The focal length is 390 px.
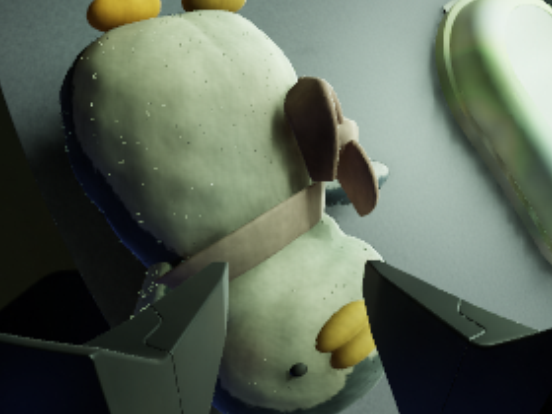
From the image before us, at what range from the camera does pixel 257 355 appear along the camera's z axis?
5.66 inches

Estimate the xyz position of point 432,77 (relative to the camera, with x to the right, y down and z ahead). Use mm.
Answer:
(134, -108, 301)

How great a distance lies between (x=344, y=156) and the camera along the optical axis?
156 millimetres

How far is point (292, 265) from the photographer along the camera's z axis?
15.6 cm

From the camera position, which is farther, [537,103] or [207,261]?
[537,103]

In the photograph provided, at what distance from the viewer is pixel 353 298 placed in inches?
6.05

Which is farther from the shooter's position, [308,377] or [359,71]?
[359,71]

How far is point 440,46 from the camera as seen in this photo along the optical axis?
0.298 meters

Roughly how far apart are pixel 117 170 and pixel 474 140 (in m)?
0.279

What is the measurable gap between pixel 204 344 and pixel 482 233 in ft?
0.931

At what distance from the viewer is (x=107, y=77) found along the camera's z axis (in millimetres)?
134

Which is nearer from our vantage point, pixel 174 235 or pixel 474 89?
pixel 174 235

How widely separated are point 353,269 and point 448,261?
0.154 metres

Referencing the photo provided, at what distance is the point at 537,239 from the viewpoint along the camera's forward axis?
0.302m

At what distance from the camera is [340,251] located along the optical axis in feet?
0.561

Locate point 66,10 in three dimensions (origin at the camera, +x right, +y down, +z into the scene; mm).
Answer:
(-155, -145, 235)

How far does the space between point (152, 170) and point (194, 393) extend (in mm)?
90

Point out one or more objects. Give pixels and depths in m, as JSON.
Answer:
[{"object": "basket", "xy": [507, 58], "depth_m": 0.262}]
